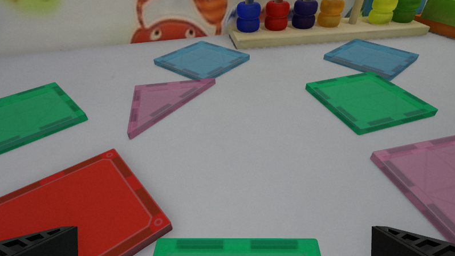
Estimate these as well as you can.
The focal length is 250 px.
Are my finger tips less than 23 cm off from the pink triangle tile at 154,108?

yes

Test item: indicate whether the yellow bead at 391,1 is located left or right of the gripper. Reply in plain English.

Right, that's it.

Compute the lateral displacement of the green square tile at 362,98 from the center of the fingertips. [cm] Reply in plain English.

About 10.8 cm right, I think.

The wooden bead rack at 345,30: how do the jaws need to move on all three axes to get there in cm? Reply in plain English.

You'd move 14.3 cm right, 19.1 cm up and 24.2 cm forward.

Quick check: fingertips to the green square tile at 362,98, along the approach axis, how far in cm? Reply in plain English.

Approx. 12.4 cm.

